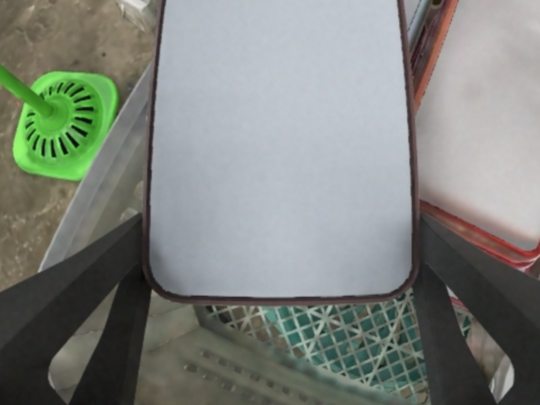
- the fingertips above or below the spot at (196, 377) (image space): above
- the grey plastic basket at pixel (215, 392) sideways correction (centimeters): 4.2 to the left
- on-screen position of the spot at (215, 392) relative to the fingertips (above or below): below
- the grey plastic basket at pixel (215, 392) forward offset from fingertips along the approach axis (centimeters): 2.7
